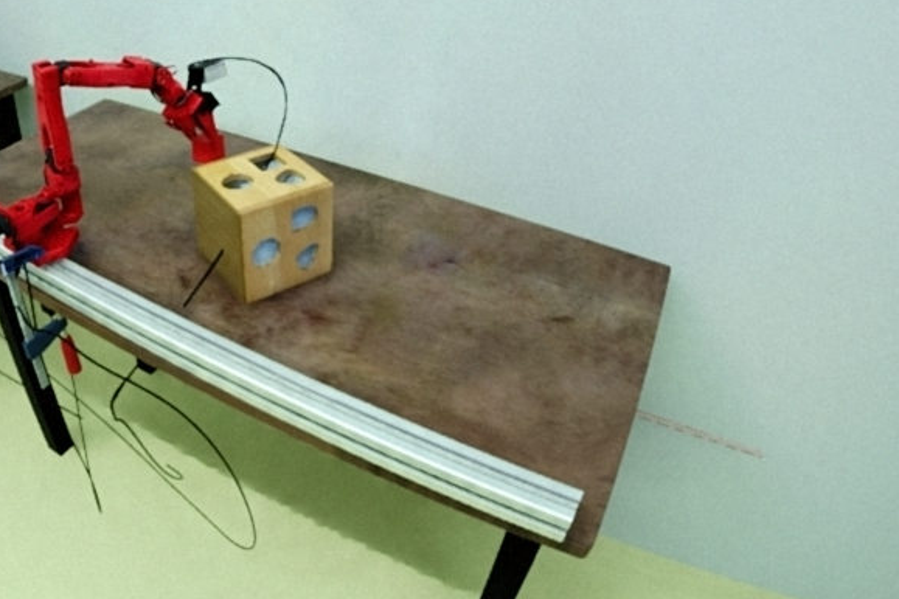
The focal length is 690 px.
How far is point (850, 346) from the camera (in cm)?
91.4
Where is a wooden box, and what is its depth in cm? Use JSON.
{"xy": [272, 214], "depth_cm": 83.0}
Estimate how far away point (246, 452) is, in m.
1.560
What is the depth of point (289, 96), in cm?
122.2
